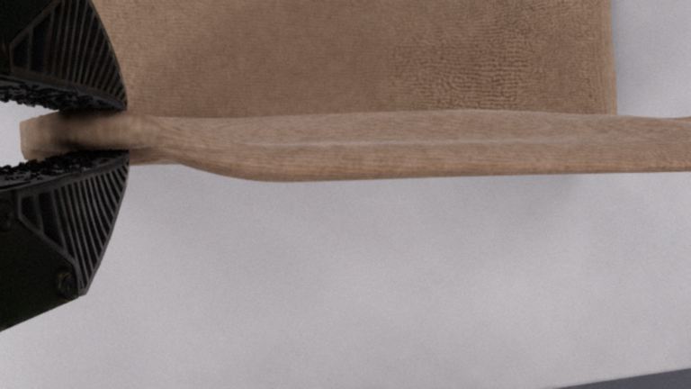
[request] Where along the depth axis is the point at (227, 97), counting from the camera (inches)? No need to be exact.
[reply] 16 inches.
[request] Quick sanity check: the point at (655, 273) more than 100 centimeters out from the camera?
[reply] Nope.
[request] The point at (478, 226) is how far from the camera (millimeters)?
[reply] 490 millimeters.
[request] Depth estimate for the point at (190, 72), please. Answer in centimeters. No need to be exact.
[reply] 41 centimeters.
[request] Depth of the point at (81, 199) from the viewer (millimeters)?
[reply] 163 millimeters.
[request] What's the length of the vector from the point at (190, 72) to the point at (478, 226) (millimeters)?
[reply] 208 millimeters.
